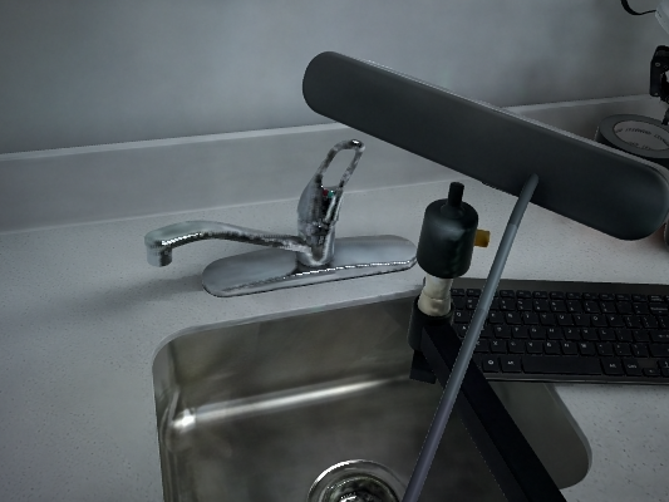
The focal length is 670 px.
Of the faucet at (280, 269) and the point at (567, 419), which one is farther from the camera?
faucet at (280, 269)
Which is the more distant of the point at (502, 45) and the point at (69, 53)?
point at (502, 45)
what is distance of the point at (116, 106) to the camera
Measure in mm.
758
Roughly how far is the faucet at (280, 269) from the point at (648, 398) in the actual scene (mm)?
403
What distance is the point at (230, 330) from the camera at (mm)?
734
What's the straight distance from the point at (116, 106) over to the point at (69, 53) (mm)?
74
